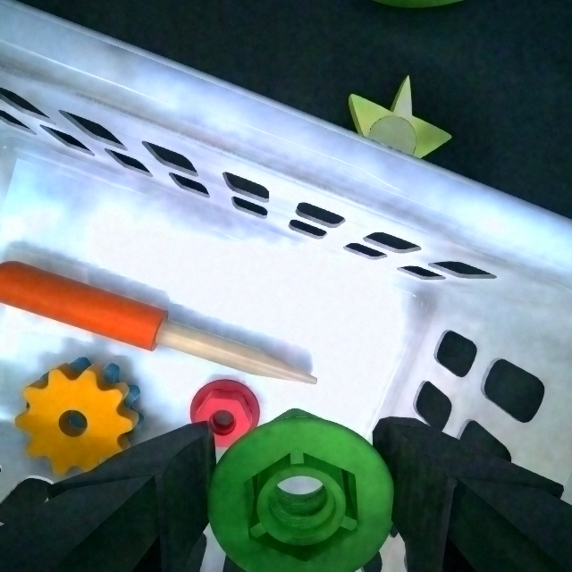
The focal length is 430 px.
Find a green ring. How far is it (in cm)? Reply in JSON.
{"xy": [242, 512], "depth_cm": 7.9}
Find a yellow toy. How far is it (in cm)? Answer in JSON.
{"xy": [51, 416], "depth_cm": 19.7}
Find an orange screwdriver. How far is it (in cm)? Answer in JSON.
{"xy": [146, 333], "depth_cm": 19.1}
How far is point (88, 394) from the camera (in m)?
0.20
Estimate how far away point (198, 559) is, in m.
0.23
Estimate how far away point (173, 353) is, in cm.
21.3
